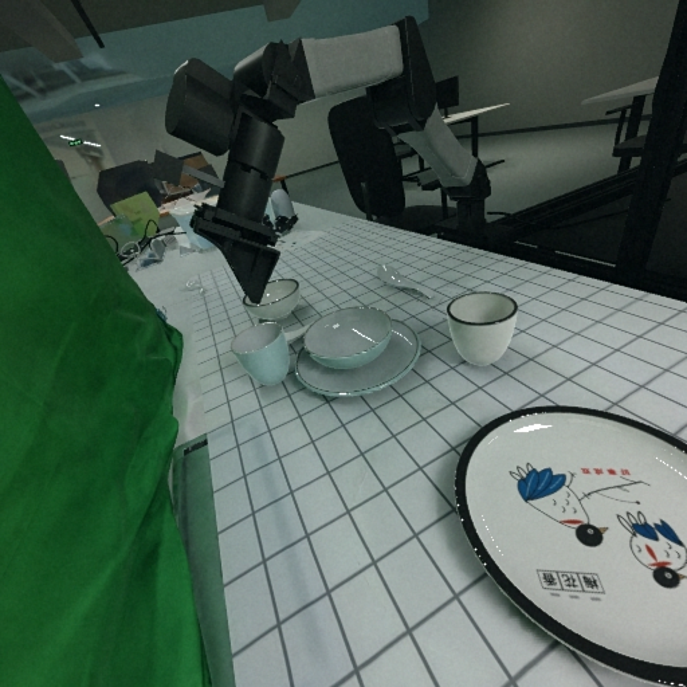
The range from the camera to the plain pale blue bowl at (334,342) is 49 cm.
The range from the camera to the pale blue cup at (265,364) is 43 cm.
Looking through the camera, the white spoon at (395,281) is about 65 cm away.
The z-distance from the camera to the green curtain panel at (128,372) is 42 cm.
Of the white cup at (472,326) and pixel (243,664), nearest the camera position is pixel (243,664).
